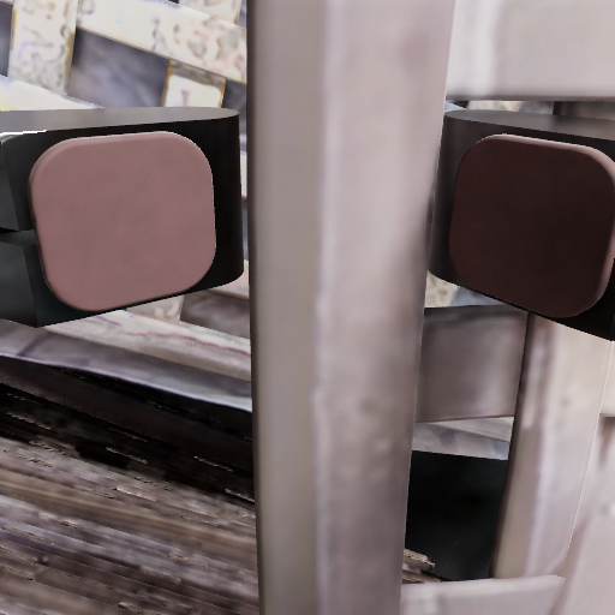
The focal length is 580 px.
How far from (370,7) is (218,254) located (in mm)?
53

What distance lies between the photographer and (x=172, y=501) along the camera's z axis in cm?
44.7

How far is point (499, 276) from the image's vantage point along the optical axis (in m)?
0.111

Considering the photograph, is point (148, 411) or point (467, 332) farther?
point (148, 411)

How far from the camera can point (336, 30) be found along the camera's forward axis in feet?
0.342

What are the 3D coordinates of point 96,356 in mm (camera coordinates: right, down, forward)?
(-138, 32, 381)

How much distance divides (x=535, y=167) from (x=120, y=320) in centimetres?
30.5

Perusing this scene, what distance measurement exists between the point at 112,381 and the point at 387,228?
451mm

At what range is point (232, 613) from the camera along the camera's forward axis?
1.141 ft

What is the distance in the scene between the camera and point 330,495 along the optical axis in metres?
0.140

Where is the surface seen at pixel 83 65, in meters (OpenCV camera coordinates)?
(-0.128, -0.139, 0.334)

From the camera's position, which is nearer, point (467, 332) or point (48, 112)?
point (48, 112)

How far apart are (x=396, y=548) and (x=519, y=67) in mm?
115

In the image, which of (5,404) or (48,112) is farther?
(5,404)

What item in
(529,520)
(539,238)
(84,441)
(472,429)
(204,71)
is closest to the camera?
(539,238)

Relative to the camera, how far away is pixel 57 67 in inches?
12.65

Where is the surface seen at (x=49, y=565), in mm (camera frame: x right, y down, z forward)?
(-147, 147, 332)

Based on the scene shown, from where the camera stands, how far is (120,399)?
0.490 meters

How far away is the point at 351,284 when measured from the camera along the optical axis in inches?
4.78

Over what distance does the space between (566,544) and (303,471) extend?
0.081 metres

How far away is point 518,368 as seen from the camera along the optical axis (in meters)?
0.143

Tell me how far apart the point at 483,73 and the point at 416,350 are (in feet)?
0.191

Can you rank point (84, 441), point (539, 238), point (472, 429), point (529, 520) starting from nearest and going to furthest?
1. point (539, 238)
2. point (529, 520)
3. point (472, 429)
4. point (84, 441)
